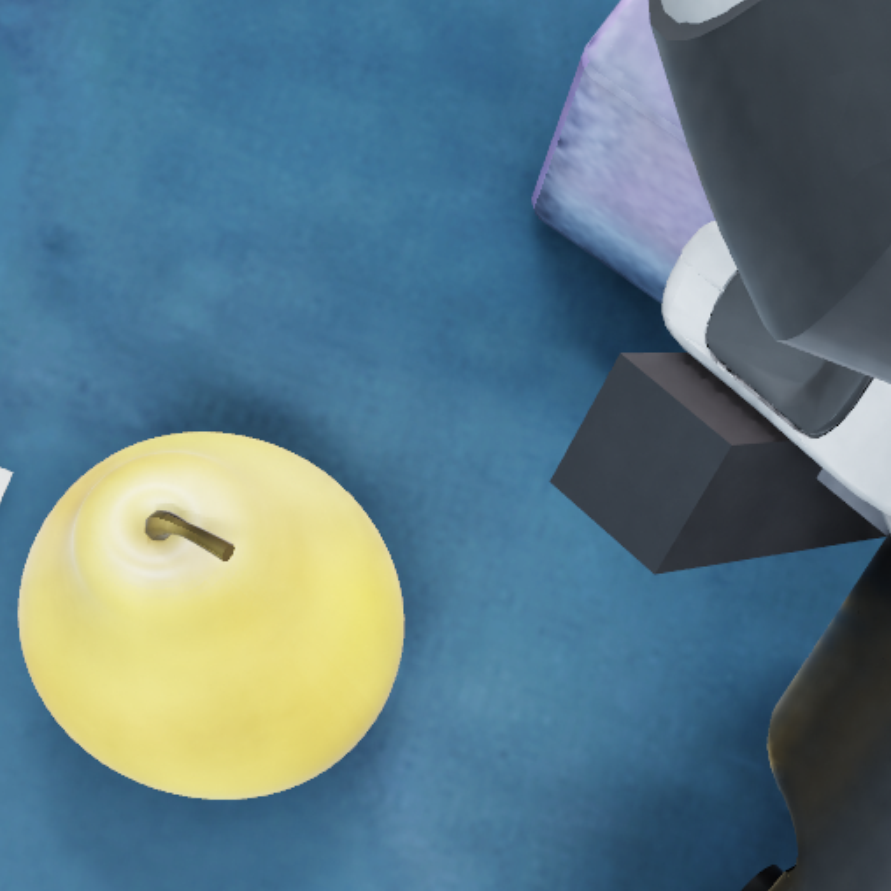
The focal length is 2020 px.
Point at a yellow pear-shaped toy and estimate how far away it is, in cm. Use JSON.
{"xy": [155, 648], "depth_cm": 36.7}
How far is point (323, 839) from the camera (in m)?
0.447
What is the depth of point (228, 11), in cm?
48.6
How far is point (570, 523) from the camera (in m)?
0.471
